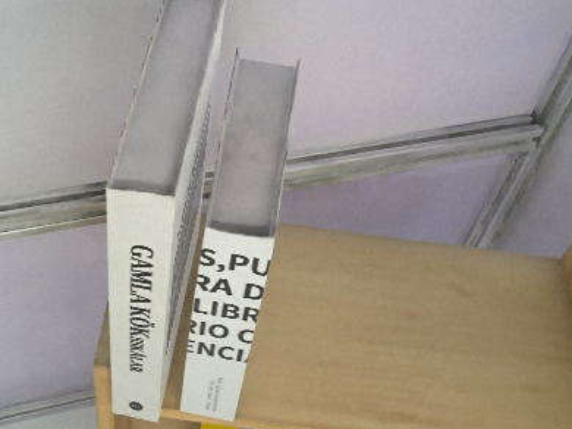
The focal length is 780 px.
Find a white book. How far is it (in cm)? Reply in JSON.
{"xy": [229, 278], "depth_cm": 44.3}
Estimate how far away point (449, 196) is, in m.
0.964
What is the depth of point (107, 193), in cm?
38.5
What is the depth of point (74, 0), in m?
0.605
